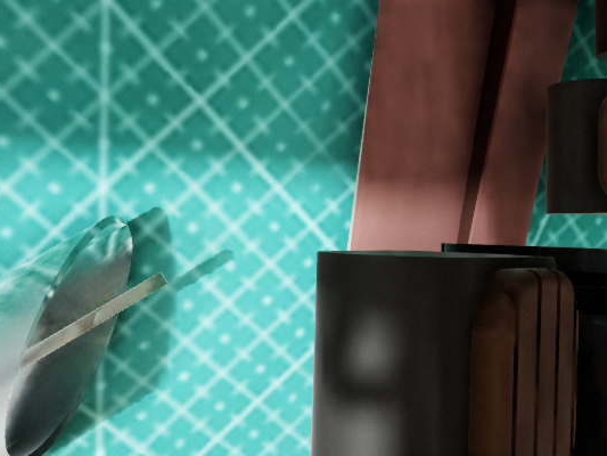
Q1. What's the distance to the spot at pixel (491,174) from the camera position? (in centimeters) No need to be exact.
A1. 11 centimeters.

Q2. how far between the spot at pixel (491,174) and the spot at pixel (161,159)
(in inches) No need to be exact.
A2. 2 inches.

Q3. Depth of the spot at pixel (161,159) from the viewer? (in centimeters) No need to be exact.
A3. 11 centimeters.

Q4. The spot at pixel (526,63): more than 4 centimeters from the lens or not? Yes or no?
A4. Yes.

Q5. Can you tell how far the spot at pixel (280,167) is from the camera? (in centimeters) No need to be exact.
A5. 11 centimeters.

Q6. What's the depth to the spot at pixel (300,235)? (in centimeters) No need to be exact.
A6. 12 centimeters.

